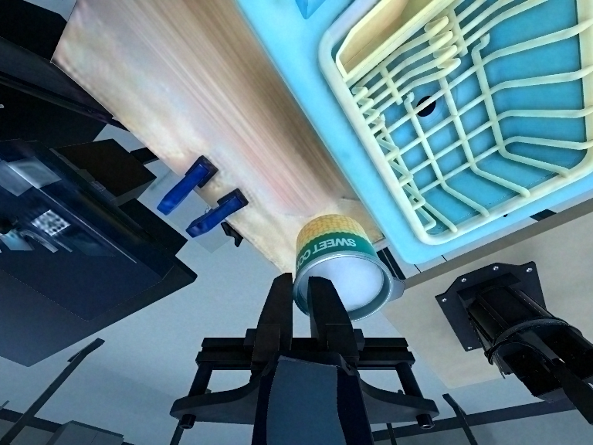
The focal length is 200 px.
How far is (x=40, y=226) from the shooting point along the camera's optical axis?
35.0 centimetres

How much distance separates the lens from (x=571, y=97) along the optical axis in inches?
5.17

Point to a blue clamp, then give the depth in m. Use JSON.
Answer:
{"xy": [197, 170], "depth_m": 0.221}

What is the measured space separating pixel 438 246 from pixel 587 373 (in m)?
0.264

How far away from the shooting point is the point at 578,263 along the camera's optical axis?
1.066 ft

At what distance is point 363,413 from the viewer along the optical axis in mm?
48

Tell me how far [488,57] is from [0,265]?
82.2 cm

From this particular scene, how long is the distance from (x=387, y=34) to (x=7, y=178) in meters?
0.541

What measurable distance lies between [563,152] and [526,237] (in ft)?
0.752

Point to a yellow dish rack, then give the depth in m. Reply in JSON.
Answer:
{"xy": [376, 35], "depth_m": 0.133}

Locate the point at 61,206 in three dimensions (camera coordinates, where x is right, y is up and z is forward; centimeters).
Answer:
(-39.2, 2.6, 32.8)

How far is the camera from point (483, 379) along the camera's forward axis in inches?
21.01

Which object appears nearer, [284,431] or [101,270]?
[284,431]

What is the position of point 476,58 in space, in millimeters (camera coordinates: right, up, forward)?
(136, 125, 149)

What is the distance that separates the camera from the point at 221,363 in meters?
0.090

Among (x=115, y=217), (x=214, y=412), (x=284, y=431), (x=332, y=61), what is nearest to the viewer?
(x=284, y=431)

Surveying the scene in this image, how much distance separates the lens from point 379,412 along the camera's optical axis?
74 millimetres

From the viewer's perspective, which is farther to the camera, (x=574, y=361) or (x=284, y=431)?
(x=574, y=361)

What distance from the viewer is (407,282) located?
1.236 feet
